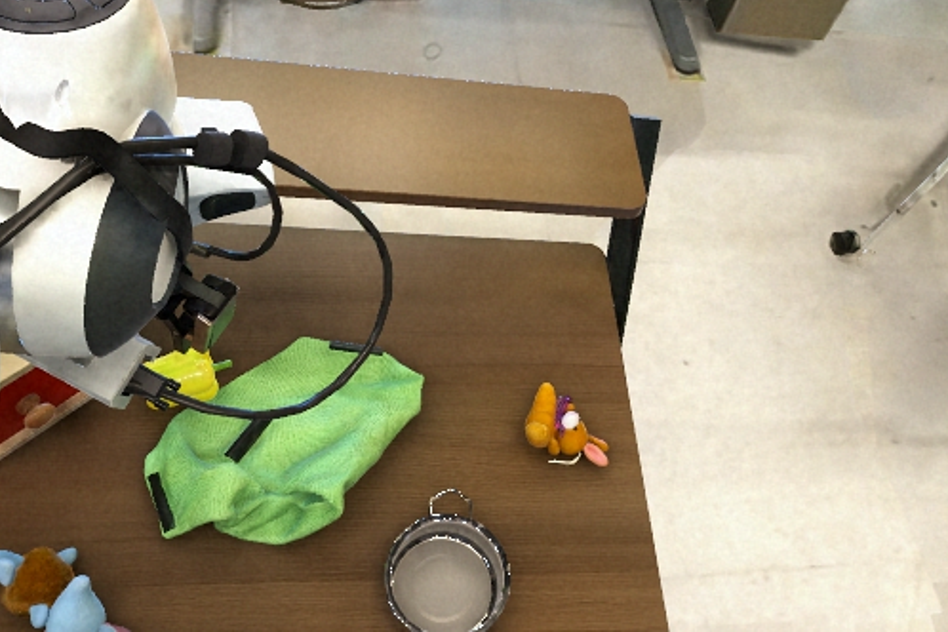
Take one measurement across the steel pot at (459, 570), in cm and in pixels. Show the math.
Physical span ≈ 9.6 cm
Opposite edges: (386, 560), (507, 560)
Span in the image = 507 - 386 = 121 px
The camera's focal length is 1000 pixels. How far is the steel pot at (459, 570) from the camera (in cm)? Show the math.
Distance from the camera = focal length · physical span / span in the image = 1000 · 9.6 / 121 = 79.3 cm
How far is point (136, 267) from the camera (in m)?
0.415
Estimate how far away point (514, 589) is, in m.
0.819
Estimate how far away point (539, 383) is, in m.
0.939
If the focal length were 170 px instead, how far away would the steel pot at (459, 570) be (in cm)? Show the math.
Distance from the camera = focal length · physical span / span in the image = 170 · 9.6 / 121 = 13.5 cm
